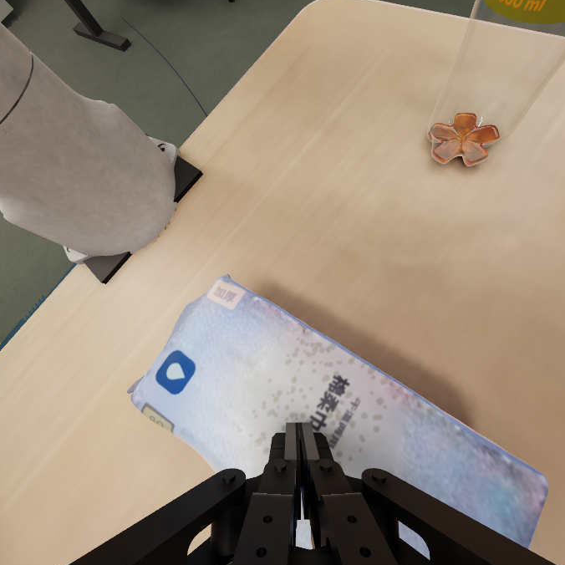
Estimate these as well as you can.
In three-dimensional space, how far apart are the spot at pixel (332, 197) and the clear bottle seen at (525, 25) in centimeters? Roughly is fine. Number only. 15
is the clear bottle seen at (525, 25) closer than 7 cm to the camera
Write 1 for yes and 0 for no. 0
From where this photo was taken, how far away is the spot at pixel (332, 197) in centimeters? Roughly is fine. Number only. 25
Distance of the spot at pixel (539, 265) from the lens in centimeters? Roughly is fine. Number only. 19
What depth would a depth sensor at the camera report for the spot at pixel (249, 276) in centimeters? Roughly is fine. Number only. 25
